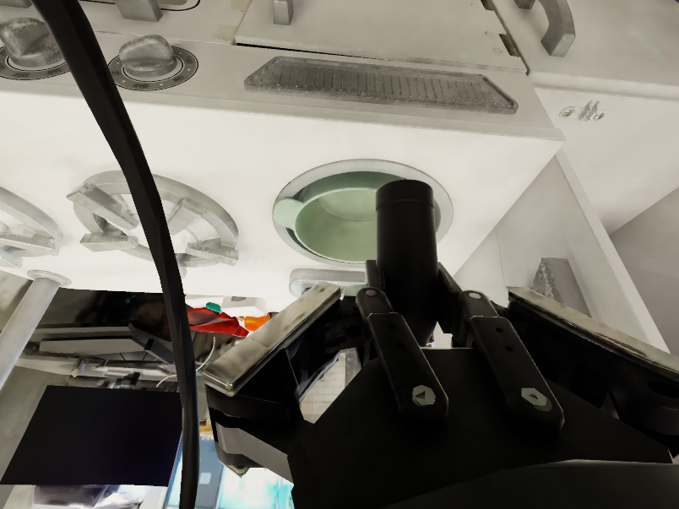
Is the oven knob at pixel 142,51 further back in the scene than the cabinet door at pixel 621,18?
No
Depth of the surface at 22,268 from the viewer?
Approximately 39 centimetres
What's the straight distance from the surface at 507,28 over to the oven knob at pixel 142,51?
Approximately 32 centimetres
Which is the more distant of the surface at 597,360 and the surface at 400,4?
The surface at 400,4
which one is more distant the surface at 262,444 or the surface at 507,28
The surface at 507,28
